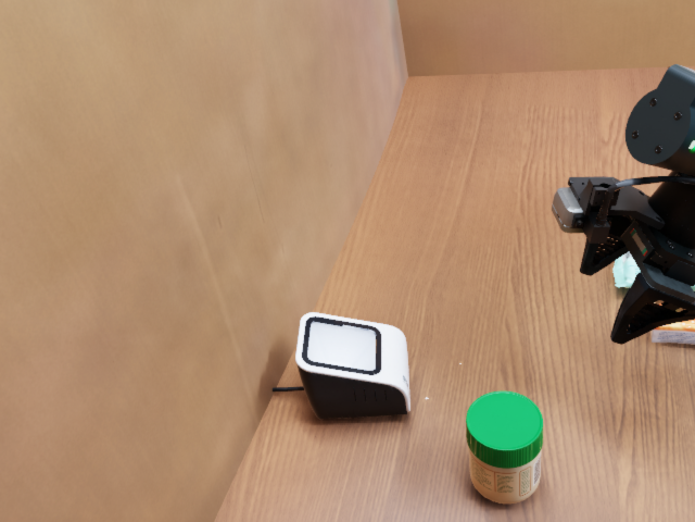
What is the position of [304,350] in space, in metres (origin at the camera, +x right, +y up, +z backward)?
(-0.043, -0.090, -0.717)

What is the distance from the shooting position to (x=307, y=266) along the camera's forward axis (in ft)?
2.893

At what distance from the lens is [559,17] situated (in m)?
1.287

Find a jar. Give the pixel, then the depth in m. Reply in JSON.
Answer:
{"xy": [484, 479], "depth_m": 0.633}

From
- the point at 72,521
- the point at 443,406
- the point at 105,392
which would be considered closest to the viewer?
the point at 72,521

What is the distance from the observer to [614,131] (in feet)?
3.755

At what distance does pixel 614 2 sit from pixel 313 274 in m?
0.782

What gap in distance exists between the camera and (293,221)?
83.8 cm

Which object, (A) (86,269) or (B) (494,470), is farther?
(B) (494,470)

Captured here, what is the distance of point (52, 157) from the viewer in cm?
47.0

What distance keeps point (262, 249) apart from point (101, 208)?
26.2cm

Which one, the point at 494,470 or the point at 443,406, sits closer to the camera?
the point at 494,470

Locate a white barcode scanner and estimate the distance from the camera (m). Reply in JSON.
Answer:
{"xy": [337, 369], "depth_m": 0.706}

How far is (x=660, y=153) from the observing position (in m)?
0.513

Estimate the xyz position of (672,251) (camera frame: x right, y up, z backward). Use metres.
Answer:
(0.260, 0.007, -0.564)

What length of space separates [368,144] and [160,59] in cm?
56.4

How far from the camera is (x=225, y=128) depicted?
68.2 cm

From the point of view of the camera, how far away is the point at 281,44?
2.611 ft

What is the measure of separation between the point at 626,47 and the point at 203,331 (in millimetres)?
1013
